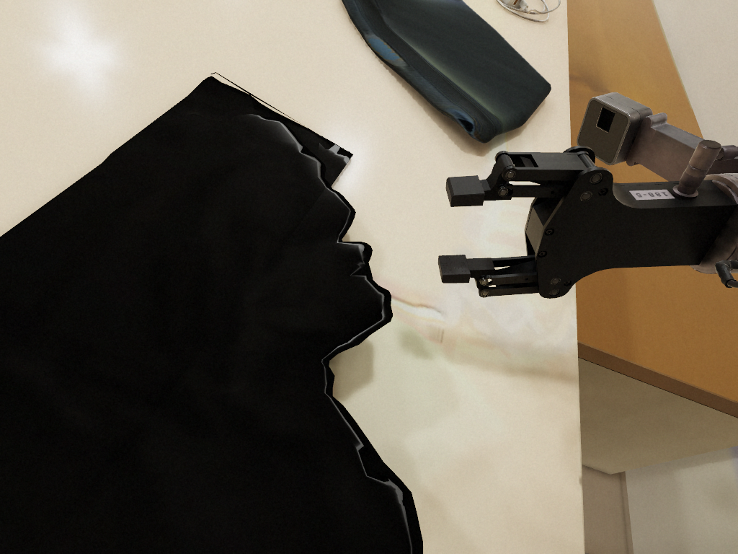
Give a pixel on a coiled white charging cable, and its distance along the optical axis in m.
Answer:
(522, 4), 0.717 m

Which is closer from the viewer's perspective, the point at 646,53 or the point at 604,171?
the point at 604,171

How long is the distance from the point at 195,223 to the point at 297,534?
0.712 ft

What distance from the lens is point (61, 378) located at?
0.742 feet

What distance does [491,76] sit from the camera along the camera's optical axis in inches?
21.19

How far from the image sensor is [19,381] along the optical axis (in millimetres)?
221

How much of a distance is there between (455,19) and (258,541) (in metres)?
0.645

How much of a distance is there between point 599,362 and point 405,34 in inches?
22.68

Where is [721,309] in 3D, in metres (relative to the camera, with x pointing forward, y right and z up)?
(0.825, 0.667, -0.061)

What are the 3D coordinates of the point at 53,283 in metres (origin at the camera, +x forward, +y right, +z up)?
(0.257, -0.186, -0.004)

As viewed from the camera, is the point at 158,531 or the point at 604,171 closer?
the point at 158,531

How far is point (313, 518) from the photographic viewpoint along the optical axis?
17.7cm

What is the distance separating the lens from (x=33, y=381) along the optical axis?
8.77 inches

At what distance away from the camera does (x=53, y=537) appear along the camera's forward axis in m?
0.182

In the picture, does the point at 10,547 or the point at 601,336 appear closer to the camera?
the point at 10,547

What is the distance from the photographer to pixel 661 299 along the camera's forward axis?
79.1 cm

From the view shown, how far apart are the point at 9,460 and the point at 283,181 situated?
0.806 feet

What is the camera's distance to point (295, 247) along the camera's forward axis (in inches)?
12.60
